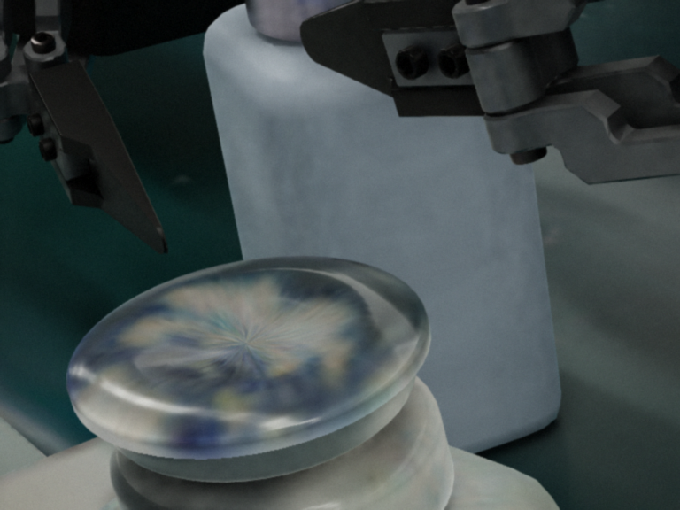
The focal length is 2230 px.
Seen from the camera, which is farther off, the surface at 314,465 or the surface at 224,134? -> surface at 224,134
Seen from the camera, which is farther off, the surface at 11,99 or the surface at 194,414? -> surface at 11,99
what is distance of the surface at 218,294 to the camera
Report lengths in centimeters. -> 26.8
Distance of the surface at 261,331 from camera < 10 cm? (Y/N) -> N.
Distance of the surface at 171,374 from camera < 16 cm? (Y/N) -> N.
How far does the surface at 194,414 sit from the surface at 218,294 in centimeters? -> 2.7
